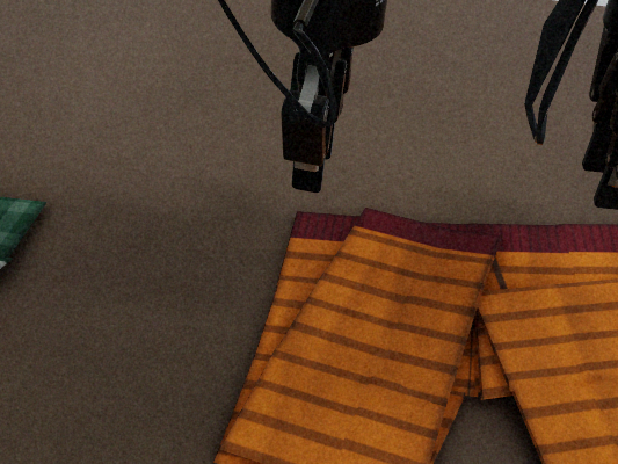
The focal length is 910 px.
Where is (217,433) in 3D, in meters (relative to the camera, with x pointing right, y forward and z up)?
(-0.059, 0.586, -0.130)

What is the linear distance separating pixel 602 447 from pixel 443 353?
0.12 metres

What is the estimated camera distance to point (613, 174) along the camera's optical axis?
0.61 metres

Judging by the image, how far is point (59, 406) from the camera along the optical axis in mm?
608

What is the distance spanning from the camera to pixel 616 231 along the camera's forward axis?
699mm

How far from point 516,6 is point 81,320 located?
57.9 cm

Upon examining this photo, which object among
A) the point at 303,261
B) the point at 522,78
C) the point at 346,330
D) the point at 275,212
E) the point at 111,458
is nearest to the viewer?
the point at 111,458

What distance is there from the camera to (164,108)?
862mm

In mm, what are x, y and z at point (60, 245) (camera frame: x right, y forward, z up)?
(-198, 727, -11)

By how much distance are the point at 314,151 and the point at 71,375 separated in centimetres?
22.8

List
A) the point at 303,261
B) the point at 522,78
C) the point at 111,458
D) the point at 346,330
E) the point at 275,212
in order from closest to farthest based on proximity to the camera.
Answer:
the point at 111,458 → the point at 346,330 → the point at 303,261 → the point at 275,212 → the point at 522,78

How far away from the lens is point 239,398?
599 millimetres

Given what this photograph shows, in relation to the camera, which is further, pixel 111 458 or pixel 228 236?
pixel 228 236

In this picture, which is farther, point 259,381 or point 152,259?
point 152,259

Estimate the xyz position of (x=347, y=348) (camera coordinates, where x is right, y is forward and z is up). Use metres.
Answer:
(0.026, 0.621, -0.080)

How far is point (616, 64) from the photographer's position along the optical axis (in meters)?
0.60

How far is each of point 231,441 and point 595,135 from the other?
0.33m

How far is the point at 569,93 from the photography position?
84.6cm

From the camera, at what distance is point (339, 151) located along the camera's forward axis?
799mm

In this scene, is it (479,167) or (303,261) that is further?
(479,167)

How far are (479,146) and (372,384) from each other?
11.18 inches

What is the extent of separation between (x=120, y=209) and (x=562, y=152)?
37.9 centimetres

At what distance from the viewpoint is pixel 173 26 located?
3.201 feet
